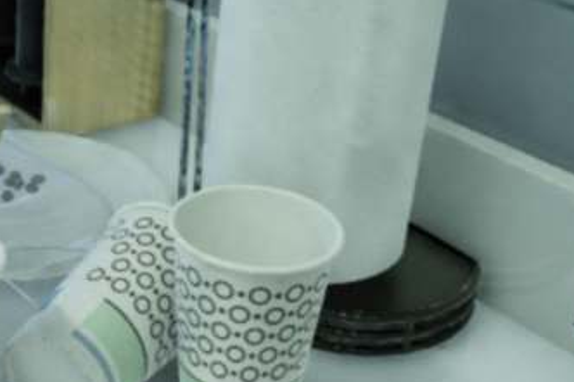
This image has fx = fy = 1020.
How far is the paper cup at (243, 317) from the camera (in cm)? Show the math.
Actual size ≈ 7.1 cm
Edge pixels: (176, 317), (317, 317)
Size in the image = 317 - 176 = 141 px
Depth = focal length × actual size / size in the image = 1020 × 7.1 / 141 = 51.4 cm
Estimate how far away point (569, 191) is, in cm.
61.6
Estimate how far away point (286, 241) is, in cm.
55.5
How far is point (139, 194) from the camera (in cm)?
76.1
